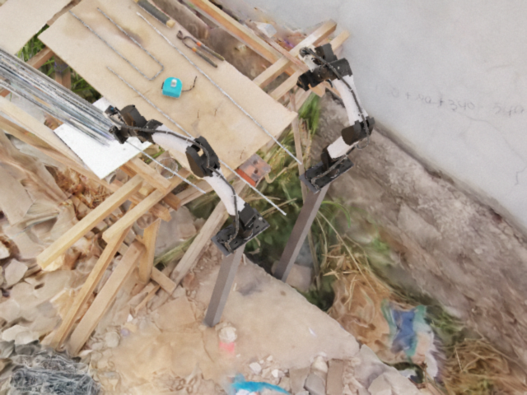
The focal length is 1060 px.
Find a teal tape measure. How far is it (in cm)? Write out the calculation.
Pixel: (174, 86)
Endpoints: (162, 84), (181, 89)
Apparent size = sqrt((181 - 162)**2 + (89 - 84)**2) = 20 px
True size ~ 8.2 cm
Distance from the camera = focal length * true size / apparent size = 1060 * 8.2 / 20 = 434.6 cm
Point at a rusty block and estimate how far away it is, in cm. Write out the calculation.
Pixel: (252, 166)
Endpoints: (245, 161), (260, 175)
Apparent size = sqrt((260 - 245)**2 + (175 - 161)**2) = 21 px
True size ~ 8.5 cm
Distance from the camera = focal length * true size / apparent size = 1060 * 8.5 / 21 = 429.0 cm
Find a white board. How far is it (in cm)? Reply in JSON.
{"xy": [118, 155], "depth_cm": 417.9}
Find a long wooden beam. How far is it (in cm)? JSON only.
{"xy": [6, 106], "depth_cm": 421.9}
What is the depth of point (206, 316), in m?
4.919
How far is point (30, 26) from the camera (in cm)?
439.8
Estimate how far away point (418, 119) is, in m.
4.862
